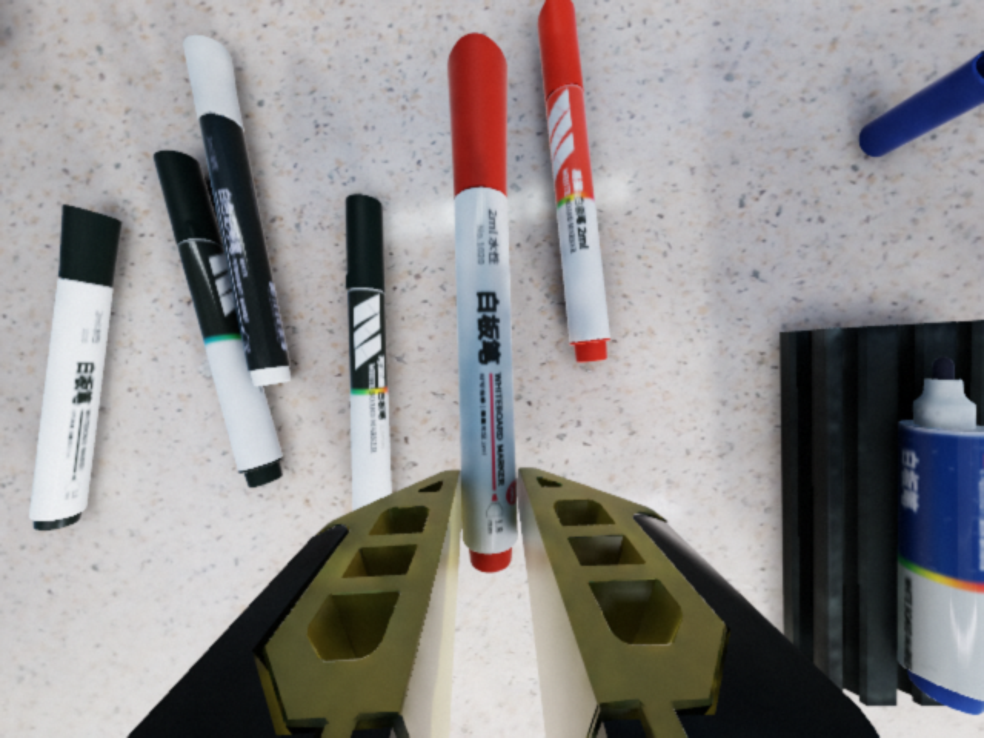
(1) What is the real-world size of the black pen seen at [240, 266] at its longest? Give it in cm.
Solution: 11.3 cm
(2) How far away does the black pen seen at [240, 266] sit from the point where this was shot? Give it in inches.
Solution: 4.9 in
